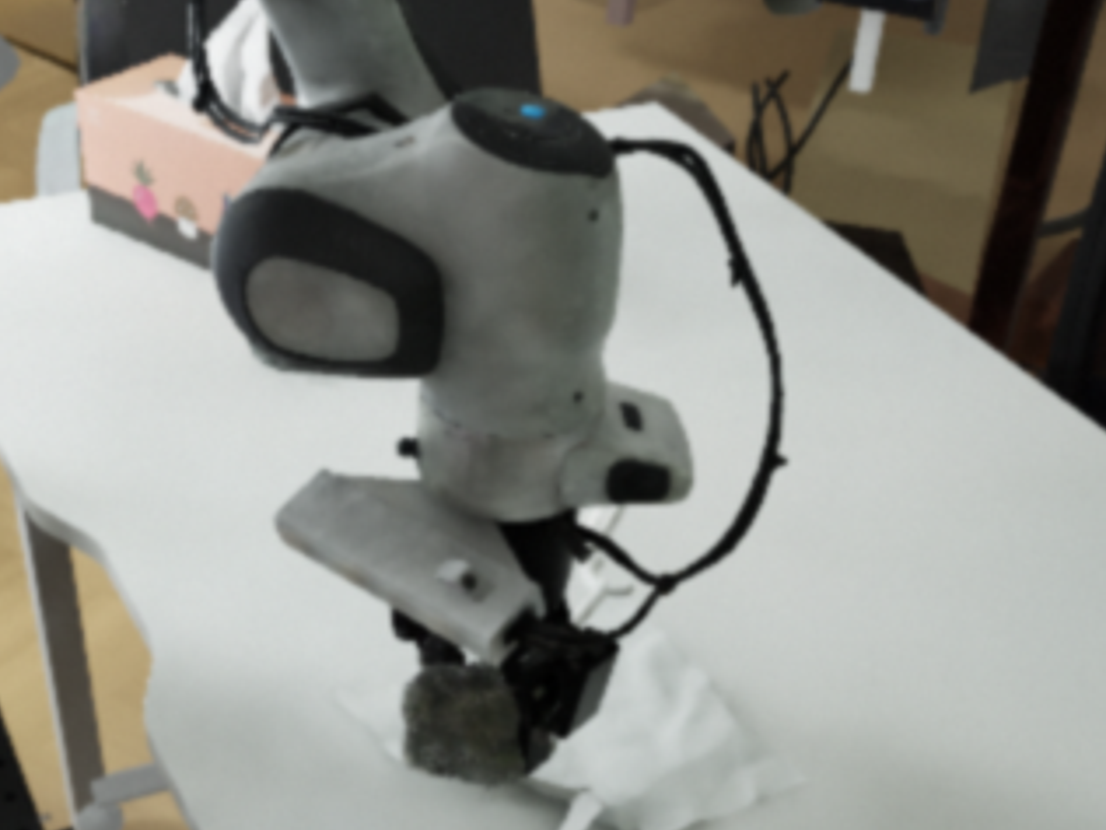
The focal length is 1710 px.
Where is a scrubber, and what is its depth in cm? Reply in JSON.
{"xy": [467, 723], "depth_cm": 88.8}
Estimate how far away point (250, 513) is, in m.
1.215
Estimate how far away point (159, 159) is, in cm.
144.7
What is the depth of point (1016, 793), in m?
1.044
